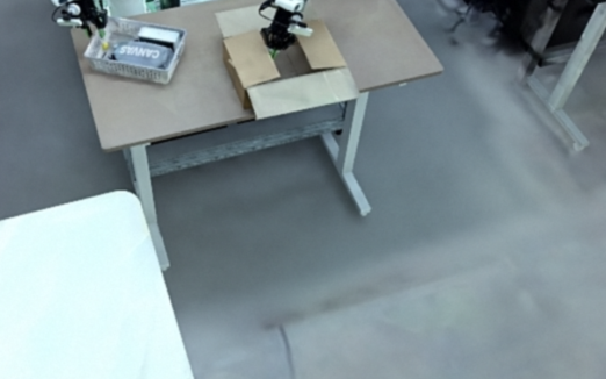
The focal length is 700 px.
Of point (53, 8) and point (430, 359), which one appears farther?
point (53, 8)

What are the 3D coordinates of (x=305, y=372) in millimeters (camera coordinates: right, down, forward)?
(10, 699, 2689)

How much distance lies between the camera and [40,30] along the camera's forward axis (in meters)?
3.721

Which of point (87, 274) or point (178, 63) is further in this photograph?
point (178, 63)

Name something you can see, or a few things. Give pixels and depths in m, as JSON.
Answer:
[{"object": "white basket", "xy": [98, 59], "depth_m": 2.253}]

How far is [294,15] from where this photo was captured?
217.7cm

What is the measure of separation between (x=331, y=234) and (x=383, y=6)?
3.282 feet

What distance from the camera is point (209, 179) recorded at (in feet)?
10.514

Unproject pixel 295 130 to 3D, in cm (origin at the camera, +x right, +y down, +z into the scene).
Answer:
(-3.6, -27.2, 325.5)

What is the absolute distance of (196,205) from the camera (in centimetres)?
311.3

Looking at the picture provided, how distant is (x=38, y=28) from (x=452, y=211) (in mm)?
2384

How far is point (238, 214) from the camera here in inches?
122.11

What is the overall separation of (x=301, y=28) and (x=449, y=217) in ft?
4.496

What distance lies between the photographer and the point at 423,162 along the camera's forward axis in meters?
3.366

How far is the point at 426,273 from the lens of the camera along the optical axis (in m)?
2.998

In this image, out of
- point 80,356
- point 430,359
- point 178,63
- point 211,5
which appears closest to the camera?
point 80,356

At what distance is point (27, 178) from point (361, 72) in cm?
166.7

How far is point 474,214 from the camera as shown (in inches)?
126.18
